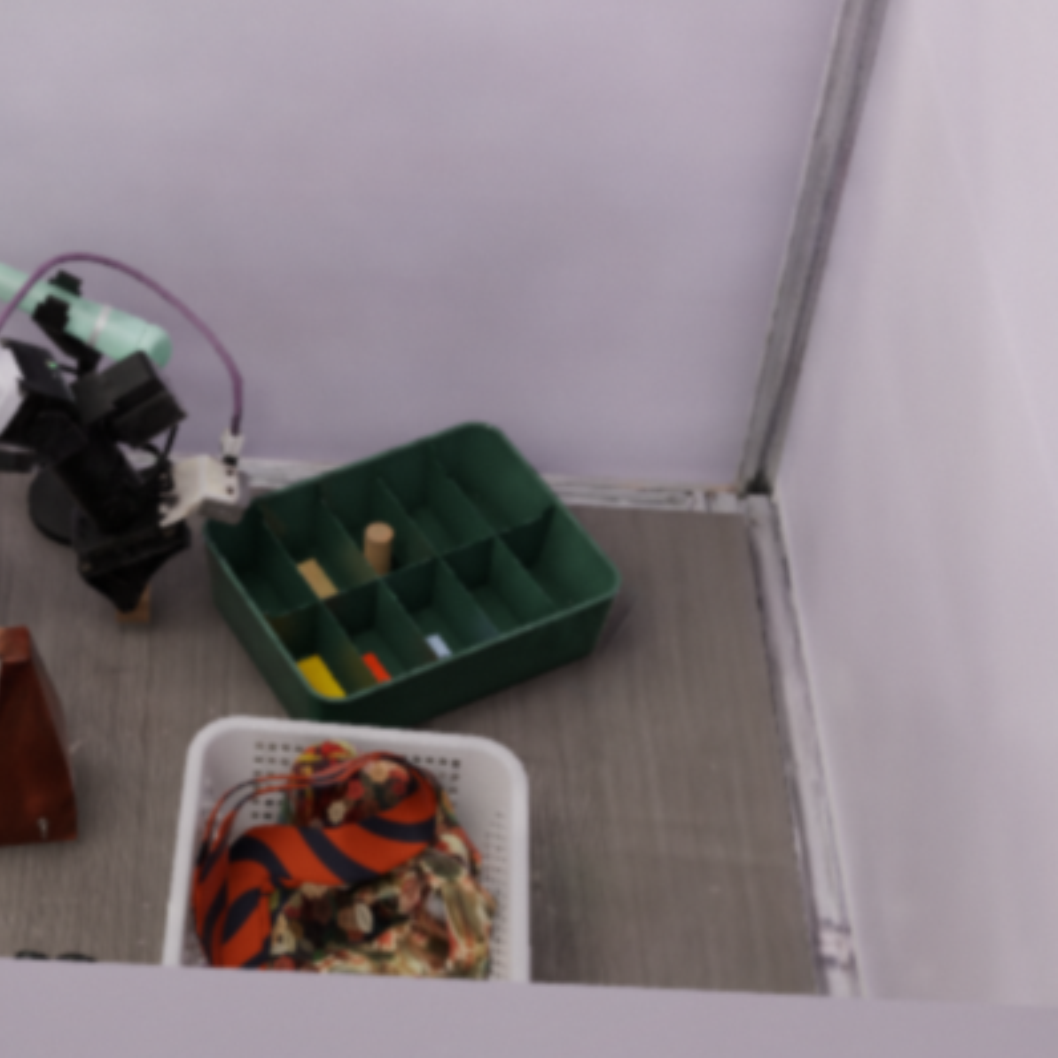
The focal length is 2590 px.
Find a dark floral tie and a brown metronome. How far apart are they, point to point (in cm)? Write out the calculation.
Dark floral tie: pixel (315, 921), depth ≈ 196.1 cm
Brown metronome: pixel (11, 801), depth ≈ 205.5 cm
Gap across the image ≈ 24.7 cm
Depth gap = 205.5 - 196.1 = 9.4 cm
Straight-line distance = sqrt(gap across the image^2 + depth gap^2) = sqrt(24.7^2 + 9.4^2) = 26.4 cm
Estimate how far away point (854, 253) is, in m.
2.173
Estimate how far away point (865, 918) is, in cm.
203.1
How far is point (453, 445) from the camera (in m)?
2.365
